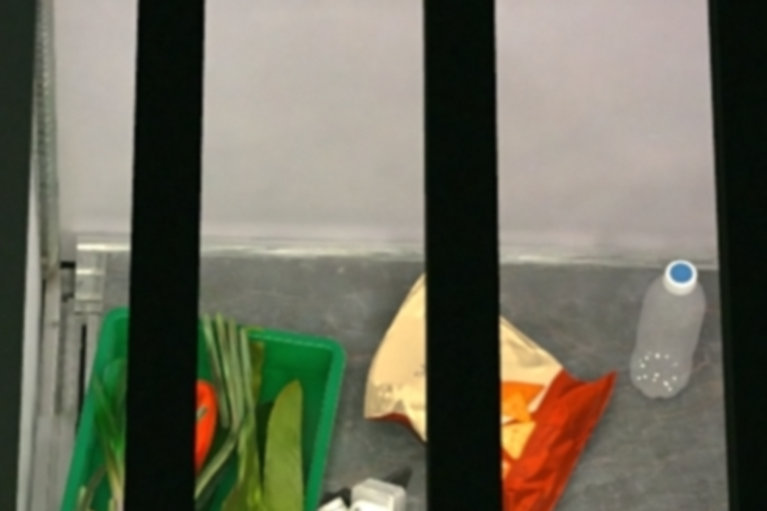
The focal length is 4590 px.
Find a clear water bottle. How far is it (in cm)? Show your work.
Location: (679, 317)
Edge pixels: (637, 330), (696, 343)
Size in pixels = sqrt((696 - 637)^2 + (343 - 330)^2) = 60 px
Real size: about 6.0 cm
Distance from the camera = focal length * real size / size in pixels = 4590 * 6.0 / 60 = 459.0 cm
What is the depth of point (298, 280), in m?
4.696
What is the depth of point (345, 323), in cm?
467.3
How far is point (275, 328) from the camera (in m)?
4.669
